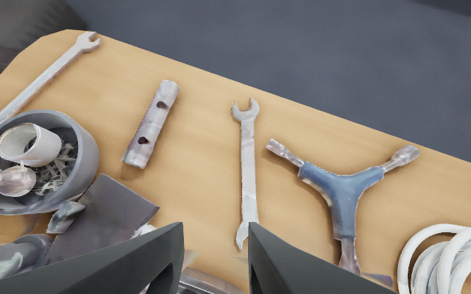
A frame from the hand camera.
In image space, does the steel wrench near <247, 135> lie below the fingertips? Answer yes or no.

no

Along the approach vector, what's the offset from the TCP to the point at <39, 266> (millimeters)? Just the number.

53

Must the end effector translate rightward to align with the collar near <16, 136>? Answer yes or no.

no

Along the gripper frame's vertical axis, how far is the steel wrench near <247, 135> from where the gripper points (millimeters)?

up 23

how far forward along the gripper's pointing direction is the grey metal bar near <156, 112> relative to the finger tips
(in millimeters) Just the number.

101

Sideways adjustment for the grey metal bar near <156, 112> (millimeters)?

left 55

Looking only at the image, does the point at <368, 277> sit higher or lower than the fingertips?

lower

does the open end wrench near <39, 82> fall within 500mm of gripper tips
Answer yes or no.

yes

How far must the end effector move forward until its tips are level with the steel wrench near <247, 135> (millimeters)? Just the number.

105

